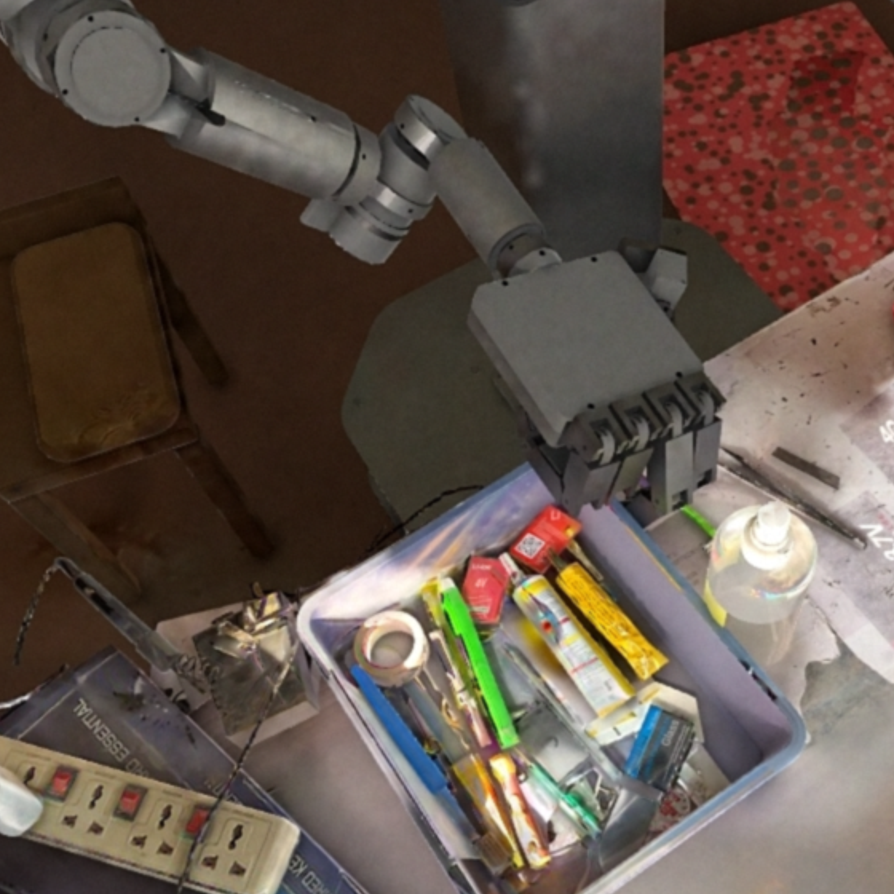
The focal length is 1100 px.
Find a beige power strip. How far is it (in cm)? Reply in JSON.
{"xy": [77, 795], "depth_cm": 73.2}
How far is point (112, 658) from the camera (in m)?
0.807
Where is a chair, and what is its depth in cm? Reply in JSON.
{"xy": [101, 388], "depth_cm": 144.3}
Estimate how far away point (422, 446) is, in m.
1.361
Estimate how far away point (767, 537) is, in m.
0.668
